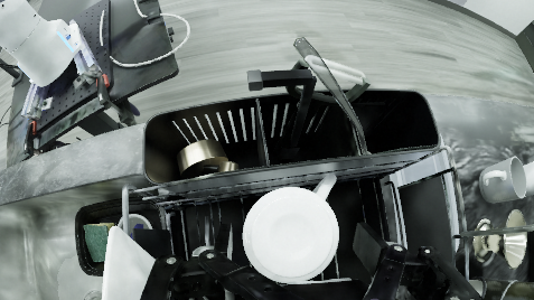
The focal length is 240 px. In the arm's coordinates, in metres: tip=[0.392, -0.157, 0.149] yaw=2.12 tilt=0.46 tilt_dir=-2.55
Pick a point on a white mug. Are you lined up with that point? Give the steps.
White mug: at (508, 172)
Spot straight below the gripper: (275, 229)
Error right in the image: about 0.422 m
Error up in the image: about 0.069 m
Image right, in the arm's axes = (cos(yaw), sin(yaw)) = (cos(2.12), sin(2.12)) = (-0.522, 0.853)
Image up, in the arm's axes = (-sin(yaw), cos(yaw)) = (-0.853, -0.522)
Move = error right * image right + error up * image up = 0.422 * (-0.522, 0.853) + 0.069 * (-0.853, -0.522) = (-0.279, 0.324) m
Goal = tip + move = (0.392, -0.157) + (-0.279, 0.324) = (0.113, 0.167) m
Distance to move = sqrt((-0.279)^2 + 0.324^2) = 0.428 m
Lined up (within 0.02 m)? 0.428 >= 0.02, so no
